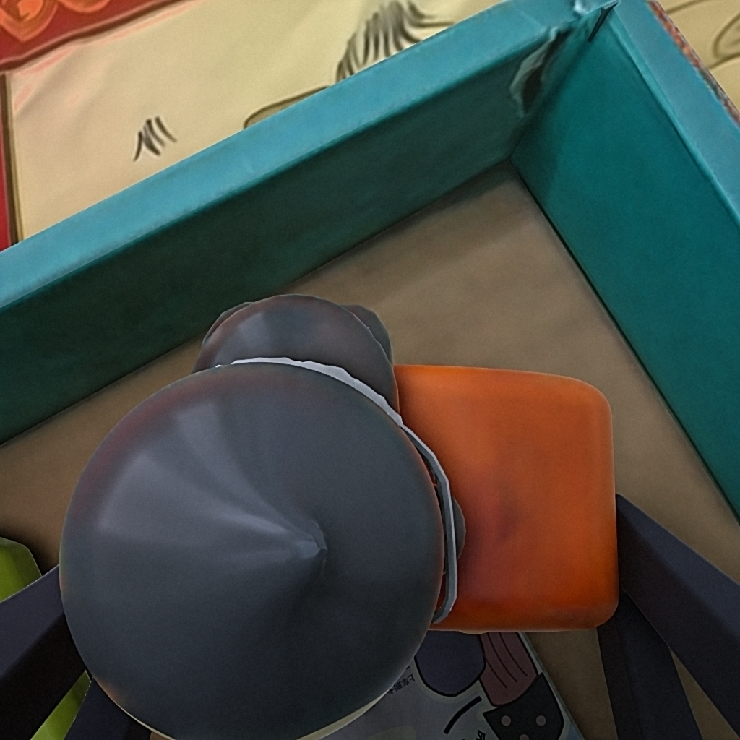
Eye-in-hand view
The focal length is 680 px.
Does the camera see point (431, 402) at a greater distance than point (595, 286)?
no

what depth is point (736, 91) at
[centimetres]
approximately 17.5 cm

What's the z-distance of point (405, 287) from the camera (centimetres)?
approximately 16.3 cm

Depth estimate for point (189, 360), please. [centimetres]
approximately 16.1 cm

